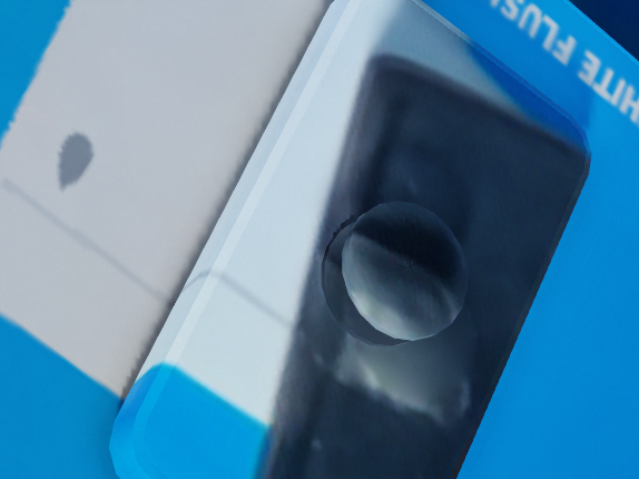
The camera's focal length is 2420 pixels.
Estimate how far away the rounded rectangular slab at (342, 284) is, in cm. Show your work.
True size: about 9.3 cm
Edges: (218, 220), (504, 369)
Size in the image = sqrt((504 - 218)^2 + (369 - 220)^2) = 322 px
Distance = focal length * true size / size in the image = 2420 * 9.3 / 322 = 69.9 cm
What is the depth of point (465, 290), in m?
0.66
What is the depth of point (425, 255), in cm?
65.0
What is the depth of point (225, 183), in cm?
66.5
